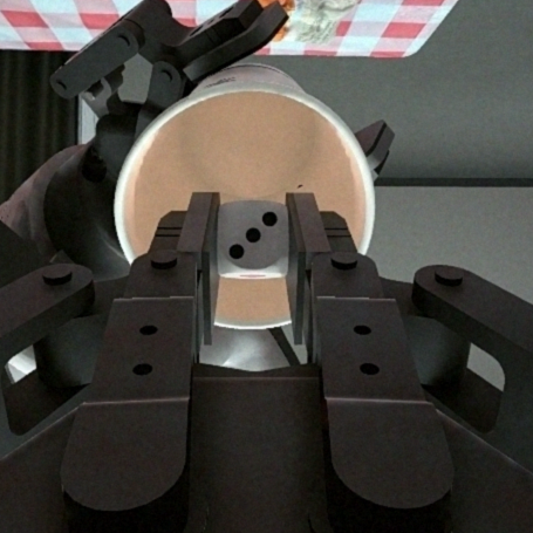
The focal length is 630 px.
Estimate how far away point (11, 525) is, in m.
0.064
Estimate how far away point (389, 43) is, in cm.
72.5
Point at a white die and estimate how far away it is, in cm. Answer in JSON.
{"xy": [239, 248], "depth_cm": 14.7}
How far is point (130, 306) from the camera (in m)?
0.093
